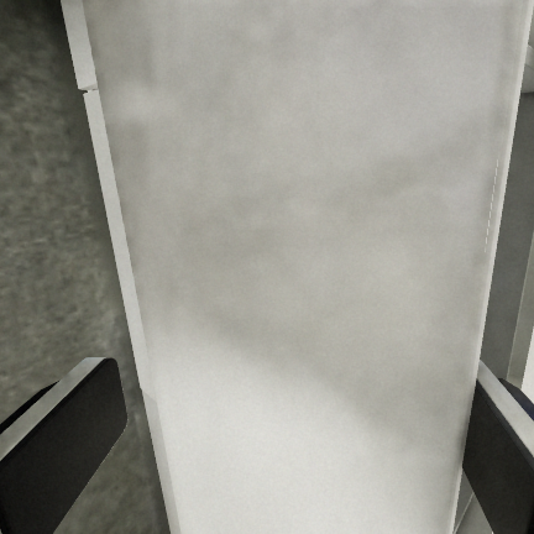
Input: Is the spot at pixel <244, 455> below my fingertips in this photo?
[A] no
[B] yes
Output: [B]
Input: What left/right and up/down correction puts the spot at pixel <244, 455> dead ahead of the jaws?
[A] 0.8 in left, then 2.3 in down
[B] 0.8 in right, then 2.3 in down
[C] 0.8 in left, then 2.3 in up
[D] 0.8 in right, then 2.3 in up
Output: [A]
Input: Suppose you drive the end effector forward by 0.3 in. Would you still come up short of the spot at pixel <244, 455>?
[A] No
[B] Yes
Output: [B]
